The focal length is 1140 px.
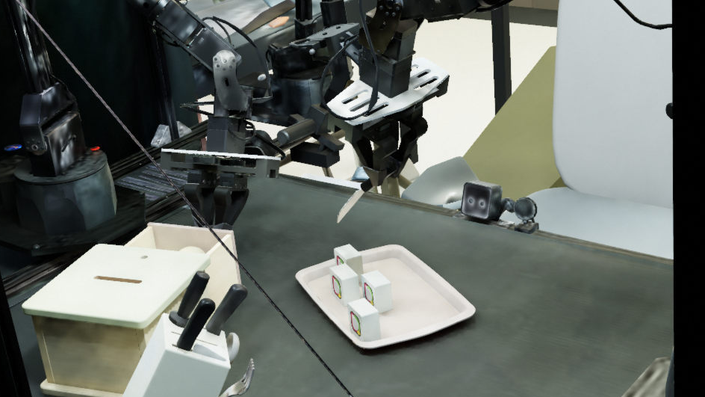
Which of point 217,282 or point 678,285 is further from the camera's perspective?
point 217,282

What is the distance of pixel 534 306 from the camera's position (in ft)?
4.30

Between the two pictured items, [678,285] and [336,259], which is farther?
[336,259]

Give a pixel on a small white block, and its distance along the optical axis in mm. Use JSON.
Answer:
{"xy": [376, 286], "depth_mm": 1306}

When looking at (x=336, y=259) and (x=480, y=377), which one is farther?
(x=336, y=259)

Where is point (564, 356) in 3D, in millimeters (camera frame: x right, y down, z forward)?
(227, 169, 1209)

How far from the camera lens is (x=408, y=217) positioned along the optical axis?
1.56 m

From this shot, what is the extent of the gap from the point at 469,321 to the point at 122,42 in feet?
2.63

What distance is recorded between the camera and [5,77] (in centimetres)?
166.6

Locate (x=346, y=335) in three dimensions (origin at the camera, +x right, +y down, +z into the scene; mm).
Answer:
(-7, 153, 1270)

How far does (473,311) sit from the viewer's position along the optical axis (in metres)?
1.29

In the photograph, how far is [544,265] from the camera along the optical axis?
139.9cm

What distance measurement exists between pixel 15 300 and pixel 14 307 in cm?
2.0

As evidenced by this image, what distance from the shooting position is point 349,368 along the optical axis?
4.026 ft

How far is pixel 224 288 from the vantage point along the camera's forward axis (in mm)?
1333

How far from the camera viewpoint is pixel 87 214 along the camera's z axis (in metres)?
1.51

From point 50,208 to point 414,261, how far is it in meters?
0.48

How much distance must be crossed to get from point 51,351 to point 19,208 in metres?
0.37

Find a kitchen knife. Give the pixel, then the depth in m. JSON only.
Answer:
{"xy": [198, 315], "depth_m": 1.028}
